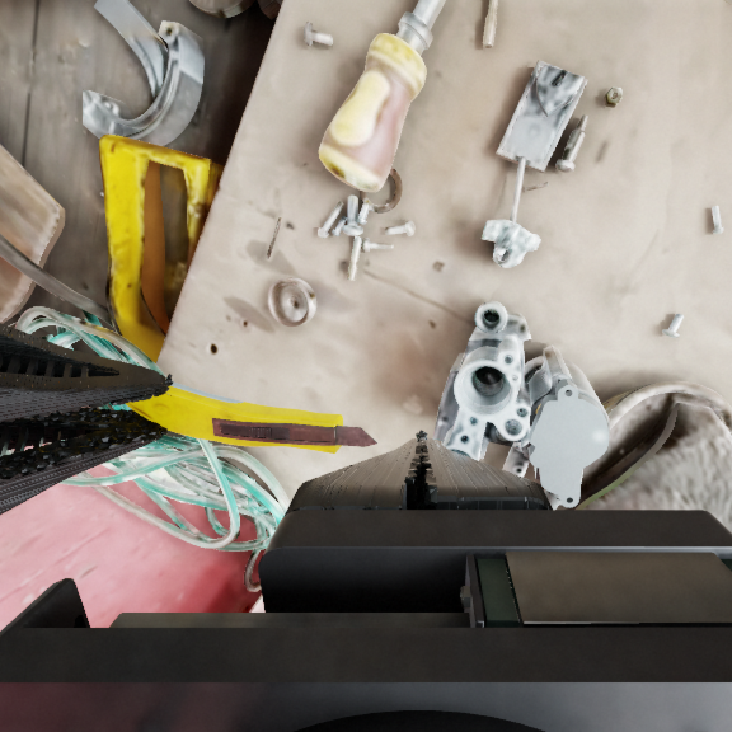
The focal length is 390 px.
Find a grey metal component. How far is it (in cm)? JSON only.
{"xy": [577, 436], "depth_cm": 15.3}
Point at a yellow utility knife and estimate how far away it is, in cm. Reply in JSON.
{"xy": [243, 425], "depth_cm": 15.4}
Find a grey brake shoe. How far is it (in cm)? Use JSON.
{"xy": [111, 113], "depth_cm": 30.5}
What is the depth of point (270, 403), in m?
0.250
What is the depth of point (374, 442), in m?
0.147
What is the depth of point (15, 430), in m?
0.151
